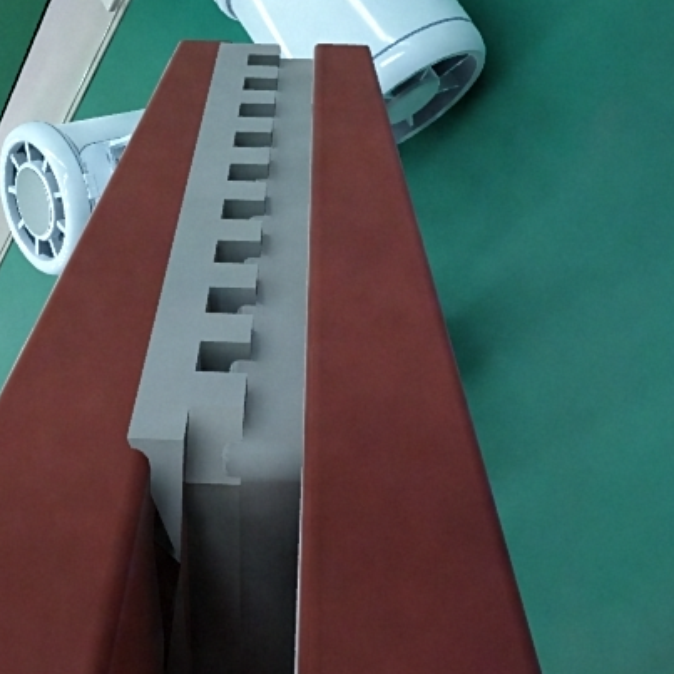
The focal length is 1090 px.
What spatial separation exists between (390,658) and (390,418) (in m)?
0.01

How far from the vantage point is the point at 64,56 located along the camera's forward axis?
0.46m

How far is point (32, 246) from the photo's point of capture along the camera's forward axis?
1.314 ft

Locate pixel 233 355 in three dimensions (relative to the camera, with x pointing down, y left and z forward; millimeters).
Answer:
(1, 4, 44)

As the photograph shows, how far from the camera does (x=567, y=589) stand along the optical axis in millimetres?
336

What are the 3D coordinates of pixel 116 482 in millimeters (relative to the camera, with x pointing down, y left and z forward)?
(5, 8, 37)

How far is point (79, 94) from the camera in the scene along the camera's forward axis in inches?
18.33

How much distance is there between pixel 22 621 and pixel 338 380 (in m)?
0.01

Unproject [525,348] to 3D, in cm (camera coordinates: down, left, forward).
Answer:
(0.3, -5.4, 32.0)

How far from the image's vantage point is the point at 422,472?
1.51 inches

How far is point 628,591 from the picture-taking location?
319mm

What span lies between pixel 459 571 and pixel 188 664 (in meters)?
0.01

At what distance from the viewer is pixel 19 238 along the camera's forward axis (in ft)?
1.32

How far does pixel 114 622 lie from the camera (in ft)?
0.11

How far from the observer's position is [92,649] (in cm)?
3.1
